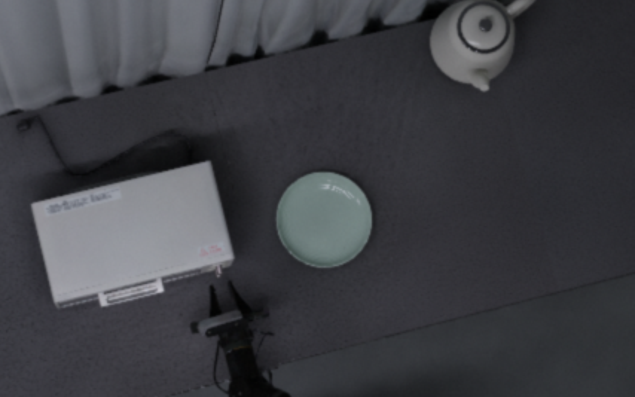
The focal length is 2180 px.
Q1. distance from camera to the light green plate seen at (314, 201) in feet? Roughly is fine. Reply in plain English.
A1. The depth of the light green plate seen at (314, 201) is 15 feet.

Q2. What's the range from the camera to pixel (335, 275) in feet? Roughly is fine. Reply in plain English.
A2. The distance from the camera to pixel (335, 275) is 15 feet.

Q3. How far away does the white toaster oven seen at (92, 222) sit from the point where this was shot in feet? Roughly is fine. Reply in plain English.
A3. Along the camera's viewing axis, the white toaster oven seen at (92, 222) is 14 feet out.

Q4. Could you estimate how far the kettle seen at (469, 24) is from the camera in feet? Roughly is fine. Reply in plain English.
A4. The z-distance from the camera to the kettle seen at (469, 24) is 14 feet.

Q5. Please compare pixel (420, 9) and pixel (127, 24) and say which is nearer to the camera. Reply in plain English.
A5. Comparing pixel (420, 9) and pixel (127, 24), the smaller distance from the camera belongs to pixel (127, 24).

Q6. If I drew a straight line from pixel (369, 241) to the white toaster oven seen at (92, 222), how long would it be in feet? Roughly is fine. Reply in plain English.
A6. As the crow flies, pixel (369, 241) to the white toaster oven seen at (92, 222) is 2 feet.

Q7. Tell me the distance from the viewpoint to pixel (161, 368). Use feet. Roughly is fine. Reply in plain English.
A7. From the lens, pixel (161, 368) is about 14 feet away.

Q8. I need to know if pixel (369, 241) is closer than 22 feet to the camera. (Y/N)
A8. Y

